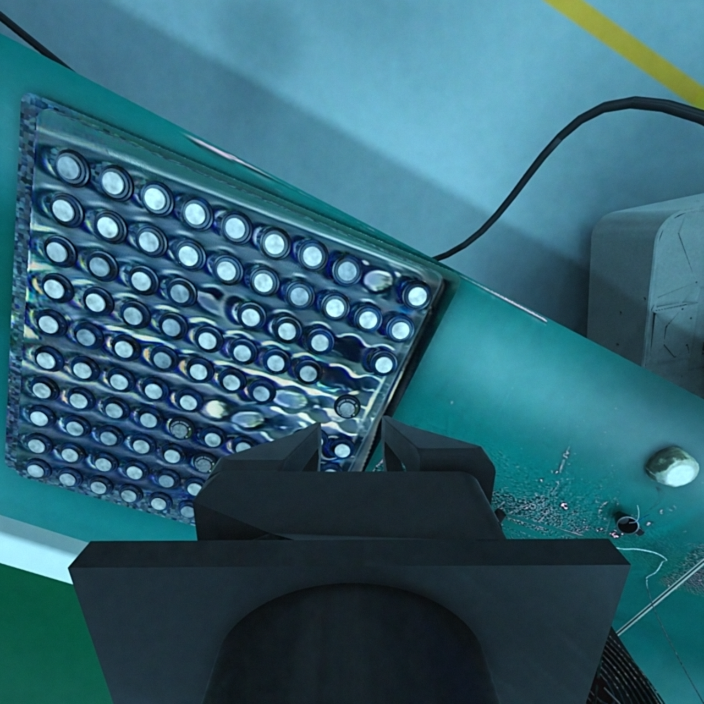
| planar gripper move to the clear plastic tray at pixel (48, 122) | Left 14 centimetres, up 14 centimetres |
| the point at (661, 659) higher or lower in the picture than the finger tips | Lower |
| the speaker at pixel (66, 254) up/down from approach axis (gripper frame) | Up 8 centimetres |
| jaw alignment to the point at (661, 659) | Right 28 centimetres, down 28 centimetres |
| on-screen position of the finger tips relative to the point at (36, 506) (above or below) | Above |
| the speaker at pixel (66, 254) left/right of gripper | Left |
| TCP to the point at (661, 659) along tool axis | 7 centimetres |
